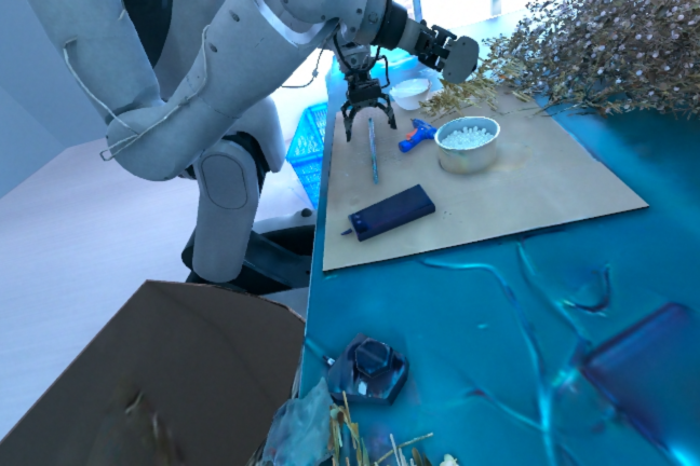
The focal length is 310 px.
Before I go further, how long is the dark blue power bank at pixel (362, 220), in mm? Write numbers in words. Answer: One hundred forty-seven millimetres
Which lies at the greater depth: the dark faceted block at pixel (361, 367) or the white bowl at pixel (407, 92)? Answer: The white bowl
